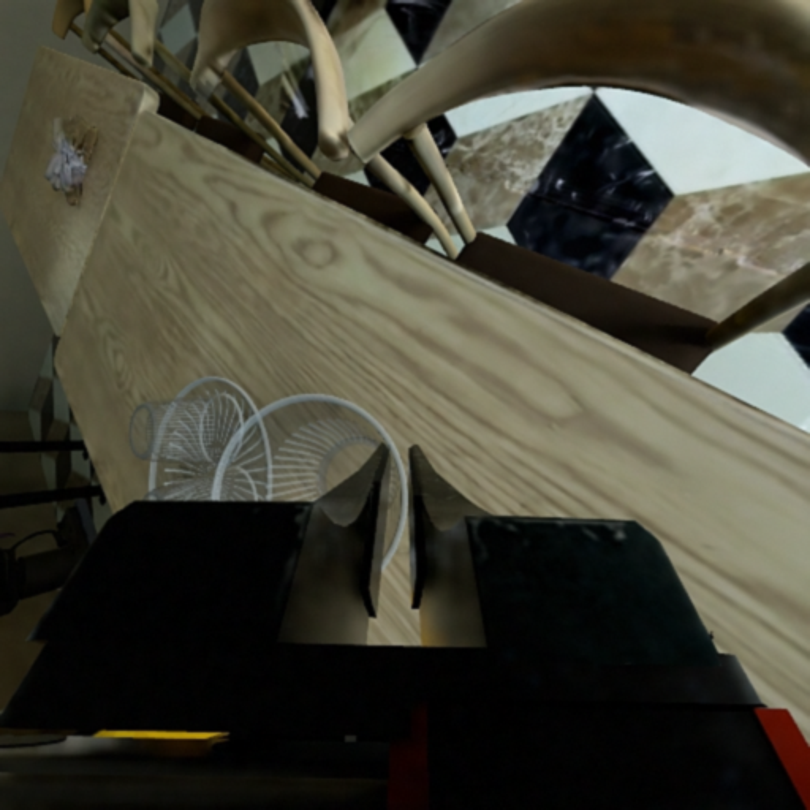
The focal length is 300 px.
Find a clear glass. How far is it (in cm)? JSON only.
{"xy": [208, 432], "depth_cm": 31.9}
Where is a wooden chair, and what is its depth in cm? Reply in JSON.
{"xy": [233, 26], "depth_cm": 45.6}
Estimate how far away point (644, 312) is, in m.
0.396
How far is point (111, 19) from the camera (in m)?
0.785
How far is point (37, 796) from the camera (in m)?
0.023
